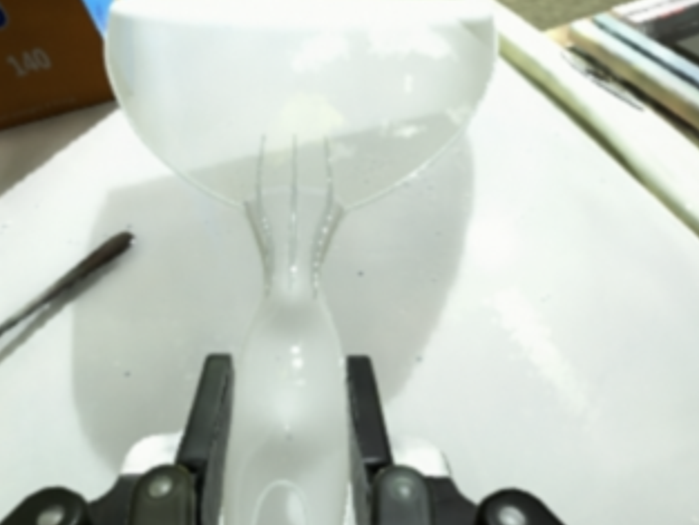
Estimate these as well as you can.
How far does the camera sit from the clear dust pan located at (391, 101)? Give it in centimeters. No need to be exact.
16 cm
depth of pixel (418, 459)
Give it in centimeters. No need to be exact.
11 cm
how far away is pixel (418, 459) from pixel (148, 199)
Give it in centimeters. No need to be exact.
24 cm
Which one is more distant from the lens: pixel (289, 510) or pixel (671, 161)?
pixel (671, 161)
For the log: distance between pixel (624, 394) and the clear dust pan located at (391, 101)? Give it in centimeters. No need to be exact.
14 cm
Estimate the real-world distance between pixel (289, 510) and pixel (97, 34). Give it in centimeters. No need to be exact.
34 cm
